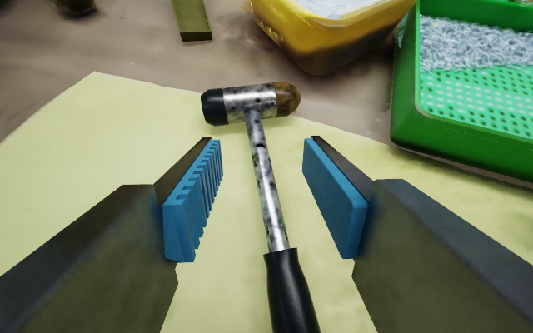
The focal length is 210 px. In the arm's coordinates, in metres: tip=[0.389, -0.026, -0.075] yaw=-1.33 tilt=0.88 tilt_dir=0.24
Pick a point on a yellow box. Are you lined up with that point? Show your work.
Yellow box: at (316, 50)
Spot straight below the gripper: (261, 177)
Offset right in the image ~ 0.040 m
Offset up in the image ~ 0.093 m
Image right, in the arm's axes = (cos(yaw), sin(yaw)) = (cos(-1.33), sin(-1.33)) = (0.238, -0.971)
Image up, in the arm's axes = (-sin(yaw), cos(yaw)) = (0.971, 0.238)
Move = offset right * image right + offset up * image up = 0.040 * (0.238, -0.971) + 0.093 * (0.971, 0.238) = (0.100, -0.017) m
New position = tip + move = (0.389, -0.026) + (0.100, -0.017) = (0.489, -0.043) m
Length of the move = sqrt(0.100**2 + (-0.017)**2) = 0.101 m
Lined up (within 0.02 m)? 0.101 >= 0.02, so no
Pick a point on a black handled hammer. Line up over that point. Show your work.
Black handled hammer: at (253, 98)
Spot straight below the gripper: (261, 177)
Offset right in the image ~ -0.004 m
Offset up in the image ~ 0.050 m
Image right, in the arm's axes = (cos(yaw), sin(yaw)) = (cos(-1.33), sin(-1.33)) = (0.238, -0.971)
Image up, in the arm's axes = (-sin(yaw), cos(yaw)) = (0.971, 0.238)
Move = offset right * image right + offset up * image up = -0.004 * (0.238, -0.971) + 0.050 * (0.971, 0.238) = (0.048, 0.016) m
New position = tip + move = (0.389, -0.026) + (0.048, 0.016) = (0.437, -0.010) m
Length of the move = sqrt(0.048**2 + 0.016**2) = 0.051 m
Lined up already (within 0.02 m)? 0.051 >= 0.02, so no
